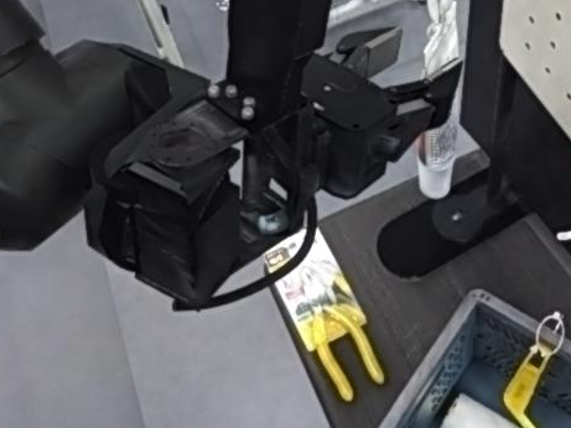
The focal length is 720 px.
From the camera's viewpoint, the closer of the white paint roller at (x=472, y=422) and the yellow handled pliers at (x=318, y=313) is the white paint roller.
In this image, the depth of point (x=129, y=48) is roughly 0.423 m.
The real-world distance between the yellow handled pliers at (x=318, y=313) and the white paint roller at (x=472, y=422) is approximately 0.199 m.
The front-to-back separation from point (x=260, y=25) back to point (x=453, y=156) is 0.267 m.
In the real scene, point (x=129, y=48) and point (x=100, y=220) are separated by 0.114 m, point to point.
